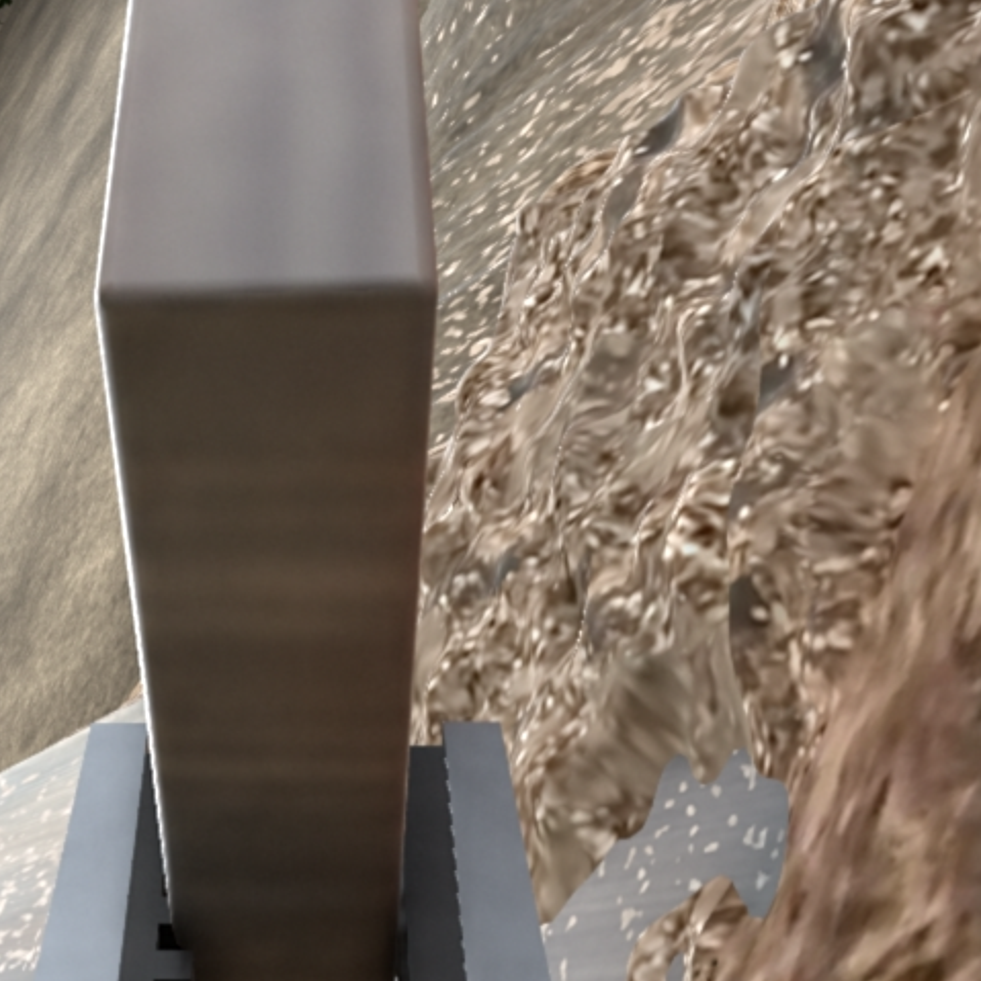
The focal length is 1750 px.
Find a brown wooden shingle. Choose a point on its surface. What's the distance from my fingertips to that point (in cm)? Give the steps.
Where the fingertips would meet: at (296, 806), depth ≈ 11.2 cm
Brown wooden shingle: at (271, 230), depth ≈ 6.4 cm
Ahead = object depth − fingertip depth = 6.4 − 11.2 = -4.8 cm
Right of the fingertips ≈ 0.0 cm
Down from the fingertips ≈ -2.7 cm
Distance = √(ahead² + right² + down²) = √((-4.8)² + 0.0² + (-2.7)²) = 5.5 cm
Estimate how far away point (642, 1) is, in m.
1.26
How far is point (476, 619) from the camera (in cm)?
51.7
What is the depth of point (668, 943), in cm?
40.1
